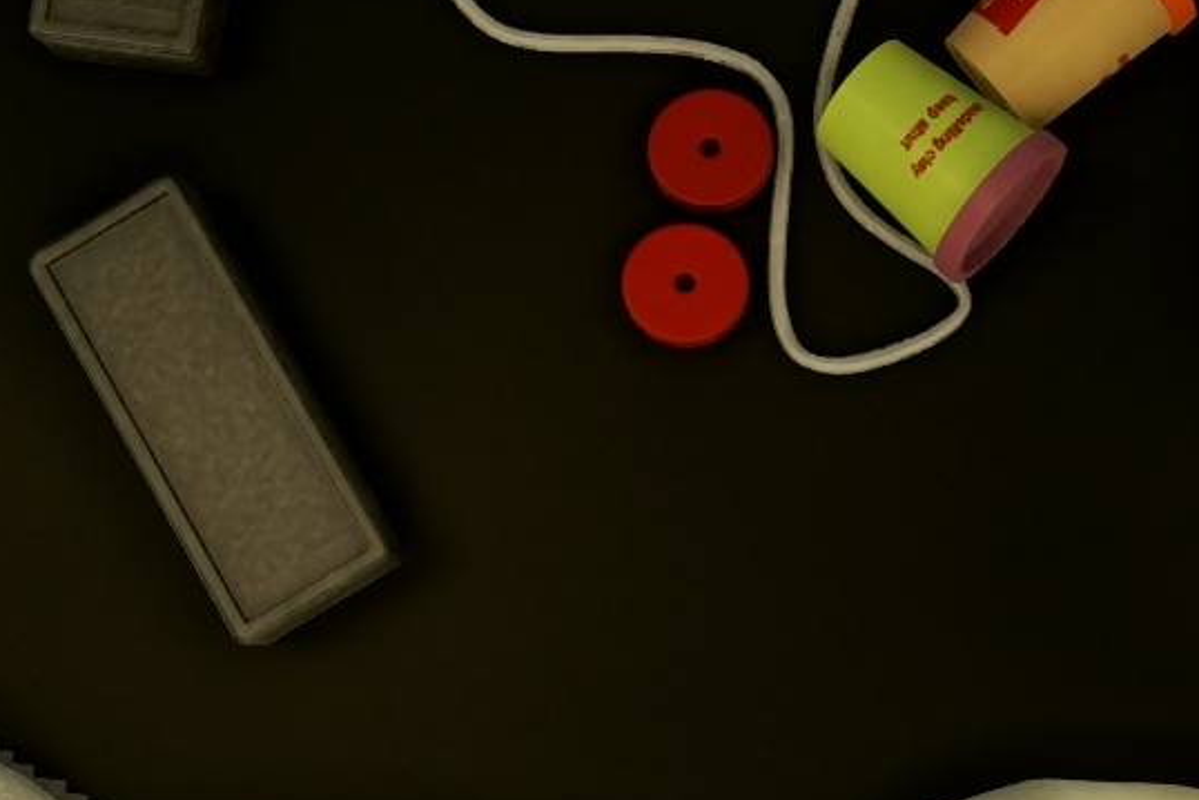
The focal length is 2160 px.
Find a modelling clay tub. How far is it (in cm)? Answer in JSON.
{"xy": [908, 137], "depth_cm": 57.6}
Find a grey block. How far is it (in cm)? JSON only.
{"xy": [281, 451], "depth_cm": 59.1}
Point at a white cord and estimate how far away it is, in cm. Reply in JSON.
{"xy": [843, 364], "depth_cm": 60.4}
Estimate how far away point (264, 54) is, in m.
0.64
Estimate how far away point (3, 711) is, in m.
0.61
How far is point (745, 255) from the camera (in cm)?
61.6
